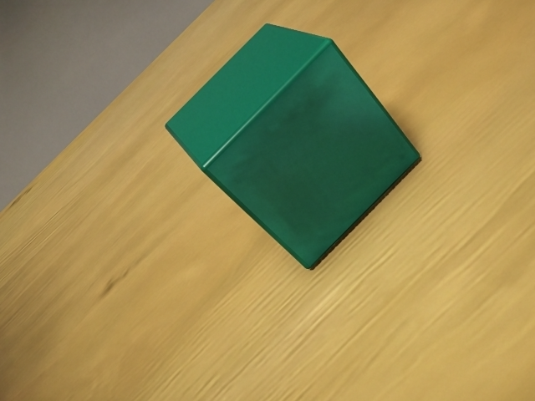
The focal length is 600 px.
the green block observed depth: 16.9 centimeters
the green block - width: 6.7 centimeters
